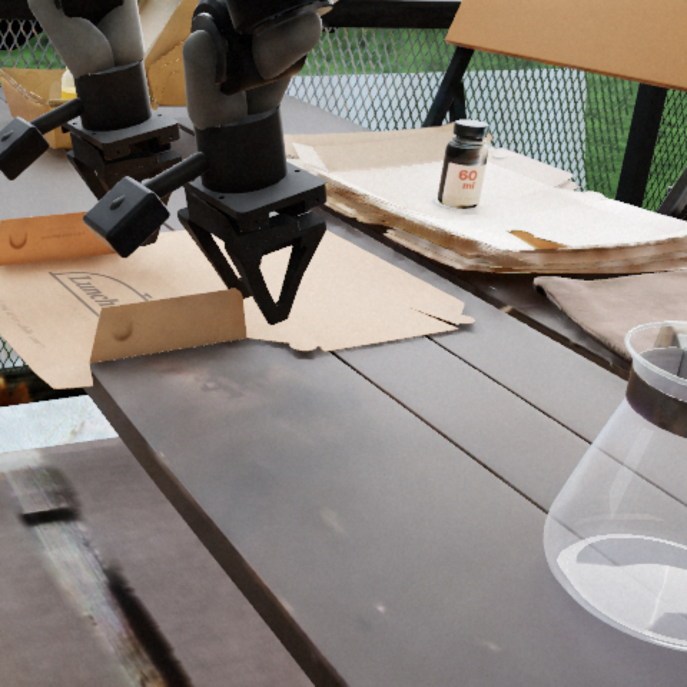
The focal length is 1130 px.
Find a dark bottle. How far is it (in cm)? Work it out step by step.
Pixel: (460, 172)
Edges: (457, 208), (469, 137)
Size in pixels = sqrt((469 - 457)^2 + (208 - 137)^2) = 72 px
Physical size: about 6.8 cm
Depth = focal length * physical size / size in pixels = 1130 * 6.8 / 72 = 106.7 cm
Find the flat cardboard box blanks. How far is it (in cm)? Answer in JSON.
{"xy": [404, 165], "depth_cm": 121.2}
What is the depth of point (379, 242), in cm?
103.0
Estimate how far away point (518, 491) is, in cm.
63.2
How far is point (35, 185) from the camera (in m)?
1.135
